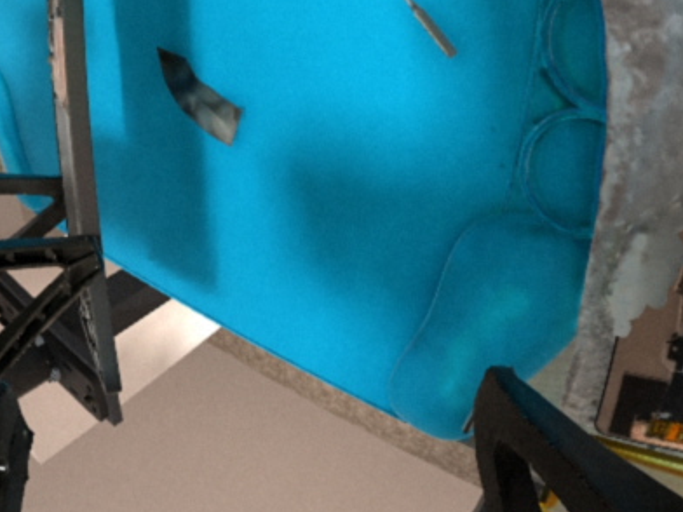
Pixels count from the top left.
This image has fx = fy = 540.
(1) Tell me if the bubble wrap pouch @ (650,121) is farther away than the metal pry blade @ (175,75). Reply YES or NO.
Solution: NO
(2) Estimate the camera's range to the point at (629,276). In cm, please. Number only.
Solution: 16.4
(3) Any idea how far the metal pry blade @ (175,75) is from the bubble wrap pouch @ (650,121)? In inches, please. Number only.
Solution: 7.9
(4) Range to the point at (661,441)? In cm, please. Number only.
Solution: 18.4
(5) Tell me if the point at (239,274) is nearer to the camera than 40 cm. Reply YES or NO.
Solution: YES
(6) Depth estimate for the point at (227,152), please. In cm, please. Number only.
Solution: 24.5
